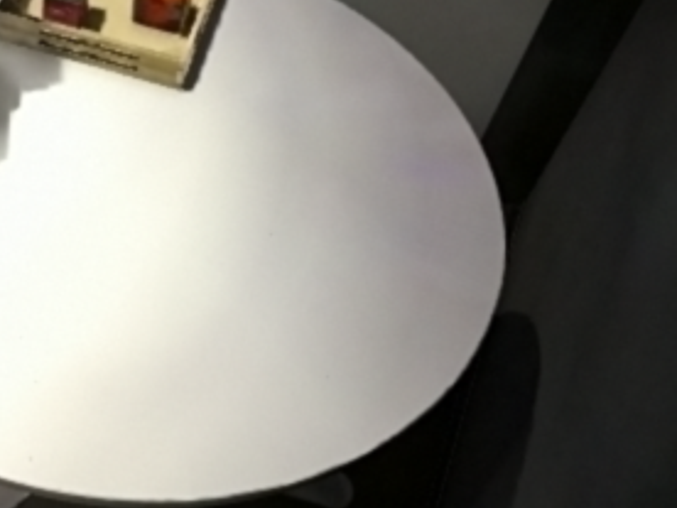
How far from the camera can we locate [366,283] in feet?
3.983

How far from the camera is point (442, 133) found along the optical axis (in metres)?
1.437

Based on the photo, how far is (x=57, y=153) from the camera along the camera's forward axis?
121.0 centimetres

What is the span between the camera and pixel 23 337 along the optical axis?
3.382ft

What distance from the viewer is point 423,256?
1.269 m

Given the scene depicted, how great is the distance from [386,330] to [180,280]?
0.252 metres

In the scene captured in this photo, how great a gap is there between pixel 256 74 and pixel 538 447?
0.647m

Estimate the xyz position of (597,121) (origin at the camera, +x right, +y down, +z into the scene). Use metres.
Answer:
(0.500, -0.264, 1.936)

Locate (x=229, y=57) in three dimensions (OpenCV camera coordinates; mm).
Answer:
(-165, -297, 1422)

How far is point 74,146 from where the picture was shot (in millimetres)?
1226

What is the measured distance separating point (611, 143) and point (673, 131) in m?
0.367

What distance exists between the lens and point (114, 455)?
979mm

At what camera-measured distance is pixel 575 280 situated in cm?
154.2

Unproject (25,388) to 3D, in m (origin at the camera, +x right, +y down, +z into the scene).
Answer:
(-0.328, 0.141, 0.995)

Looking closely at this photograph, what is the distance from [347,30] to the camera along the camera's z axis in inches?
60.70
